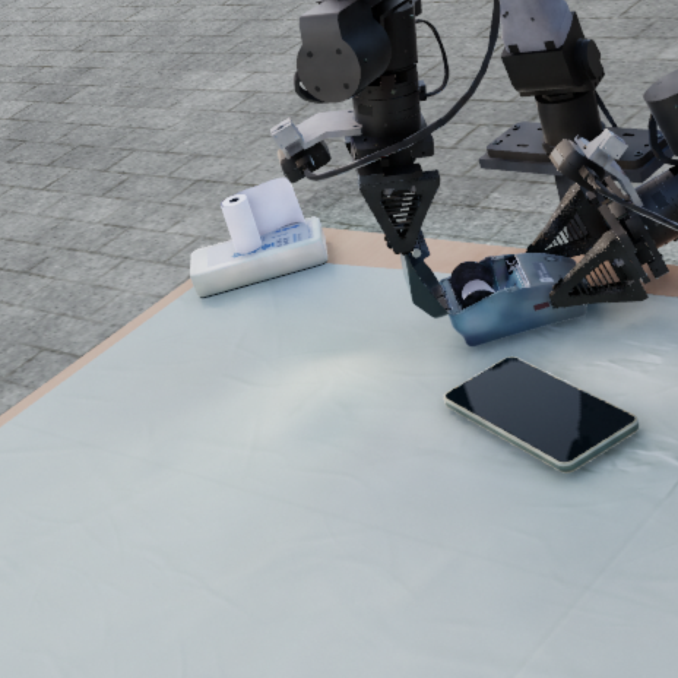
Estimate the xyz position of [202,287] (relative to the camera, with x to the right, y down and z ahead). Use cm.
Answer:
(-14.4, -5.5, 167.4)

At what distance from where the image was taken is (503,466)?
1266mm

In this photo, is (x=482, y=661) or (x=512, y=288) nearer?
(x=482, y=661)

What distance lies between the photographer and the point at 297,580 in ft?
3.968

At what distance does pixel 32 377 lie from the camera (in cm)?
281.0

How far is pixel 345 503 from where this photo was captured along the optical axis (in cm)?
128.2

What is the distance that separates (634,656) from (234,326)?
2.204 feet

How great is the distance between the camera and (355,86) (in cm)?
125.0

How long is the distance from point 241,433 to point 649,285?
0.391m

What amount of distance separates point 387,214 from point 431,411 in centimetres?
17.2

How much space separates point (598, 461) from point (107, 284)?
1.953 meters

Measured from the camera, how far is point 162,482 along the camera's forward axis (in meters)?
1.383

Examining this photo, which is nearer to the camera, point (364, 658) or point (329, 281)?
point (364, 658)

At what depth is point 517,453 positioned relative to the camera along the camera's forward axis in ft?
4.188

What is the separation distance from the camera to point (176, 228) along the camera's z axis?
10.540ft

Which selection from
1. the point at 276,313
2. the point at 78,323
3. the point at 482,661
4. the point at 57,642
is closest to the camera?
the point at 482,661

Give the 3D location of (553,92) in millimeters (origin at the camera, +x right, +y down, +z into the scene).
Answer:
(225, -259, 1685)
